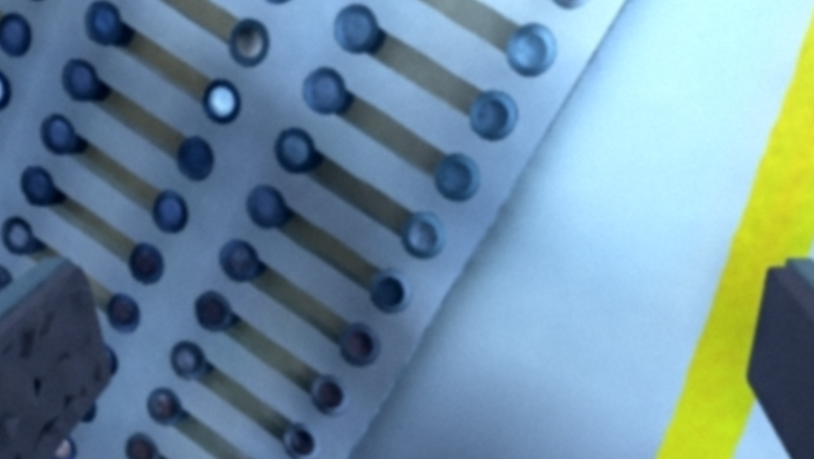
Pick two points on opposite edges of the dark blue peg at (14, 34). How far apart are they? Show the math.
True span ≈ 1.1 cm
Opposite edges: (14, 13), (14, 56)
Apparent span = 56 - 13 = 43 px
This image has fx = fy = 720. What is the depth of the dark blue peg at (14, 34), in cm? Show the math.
Depth = focal length * true span / apparent span = 720 * 1.1 / 43 = 18.4 cm
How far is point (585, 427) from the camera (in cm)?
16.9
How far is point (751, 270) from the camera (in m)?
0.154
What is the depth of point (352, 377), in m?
0.174
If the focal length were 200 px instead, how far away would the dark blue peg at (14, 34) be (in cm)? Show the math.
Depth = focal length * true span / apparent span = 200 * 1.1 / 43 = 5.1 cm
